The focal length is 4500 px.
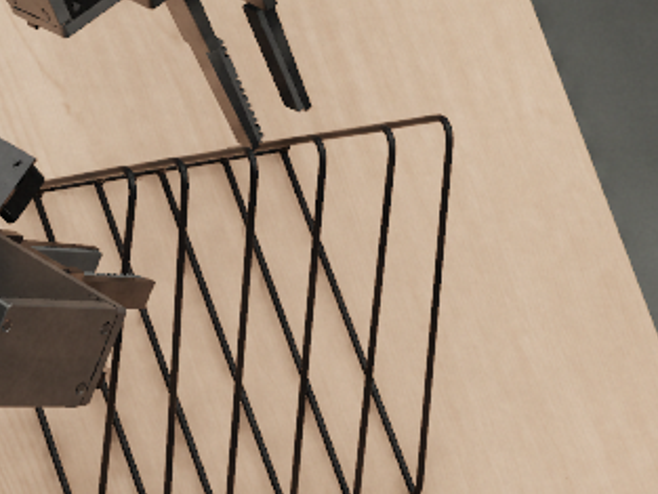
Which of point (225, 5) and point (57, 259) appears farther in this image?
point (225, 5)

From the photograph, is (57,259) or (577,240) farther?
(577,240)

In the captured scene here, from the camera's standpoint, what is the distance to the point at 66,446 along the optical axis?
6.552 ft

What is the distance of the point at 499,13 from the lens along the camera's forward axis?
2176 mm

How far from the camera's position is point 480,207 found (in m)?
2.118

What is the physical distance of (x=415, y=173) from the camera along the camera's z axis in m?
2.117

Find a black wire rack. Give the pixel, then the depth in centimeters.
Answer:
[169,162], 187.9 centimeters

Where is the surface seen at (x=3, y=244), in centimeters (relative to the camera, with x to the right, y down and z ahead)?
(-12.7, -0.1, 175.4)

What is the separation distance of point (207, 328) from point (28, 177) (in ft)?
0.956

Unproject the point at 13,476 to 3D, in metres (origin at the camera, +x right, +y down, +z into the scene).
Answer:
(-0.139, 0.101, 1.983)

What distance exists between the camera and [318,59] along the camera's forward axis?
2135 mm

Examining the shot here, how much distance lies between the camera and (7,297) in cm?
168.0

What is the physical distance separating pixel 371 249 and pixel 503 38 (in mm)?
144

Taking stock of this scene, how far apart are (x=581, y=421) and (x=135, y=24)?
0.924 feet

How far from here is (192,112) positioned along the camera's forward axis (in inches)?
82.75

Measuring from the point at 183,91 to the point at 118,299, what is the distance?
27.9 cm

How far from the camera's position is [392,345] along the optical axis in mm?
2067

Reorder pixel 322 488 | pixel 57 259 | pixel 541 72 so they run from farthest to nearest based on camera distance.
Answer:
pixel 541 72 → pixel 322 488 → pixel 57 259
